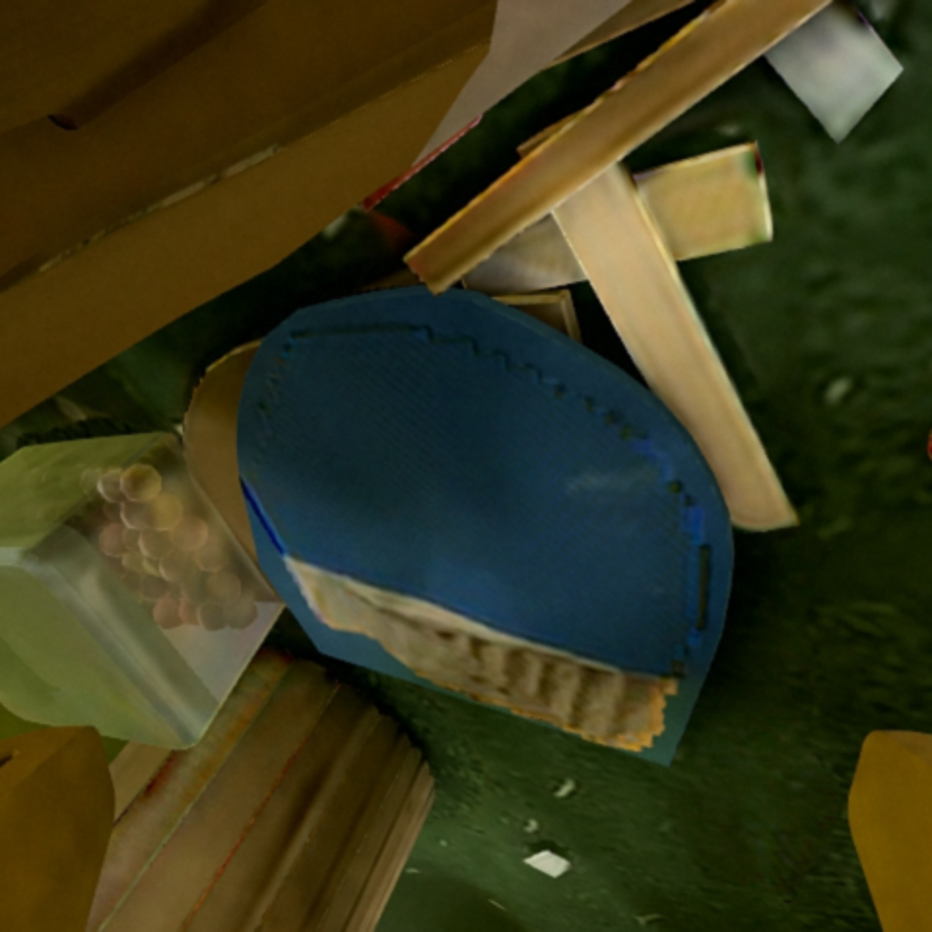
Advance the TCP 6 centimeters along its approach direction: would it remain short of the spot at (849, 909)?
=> No
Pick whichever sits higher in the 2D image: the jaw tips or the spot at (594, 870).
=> The jaw tips
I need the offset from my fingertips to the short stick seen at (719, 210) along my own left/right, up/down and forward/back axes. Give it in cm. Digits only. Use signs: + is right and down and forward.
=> (+2.2, -6.3, +0.9)
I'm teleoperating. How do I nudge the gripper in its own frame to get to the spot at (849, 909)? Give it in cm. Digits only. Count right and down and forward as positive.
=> (+7.0, +6.3, +3.1)
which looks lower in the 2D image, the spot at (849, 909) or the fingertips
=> The spot at (849, 909)
